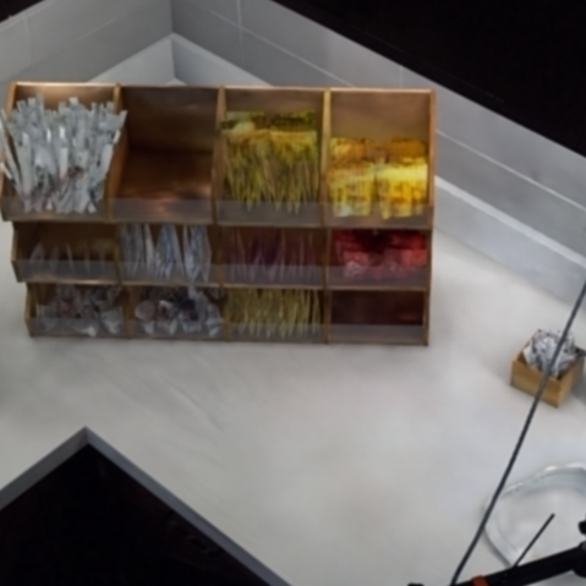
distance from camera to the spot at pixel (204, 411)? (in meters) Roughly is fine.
2.3 m
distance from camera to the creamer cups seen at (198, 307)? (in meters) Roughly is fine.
2.4 m
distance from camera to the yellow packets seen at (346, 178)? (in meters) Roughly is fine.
2.2 m
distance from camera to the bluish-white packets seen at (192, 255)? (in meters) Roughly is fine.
2.3 m
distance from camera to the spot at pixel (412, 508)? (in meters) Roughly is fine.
2.1 m
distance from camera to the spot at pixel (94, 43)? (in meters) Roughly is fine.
2.7 m
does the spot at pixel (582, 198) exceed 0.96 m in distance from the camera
yep
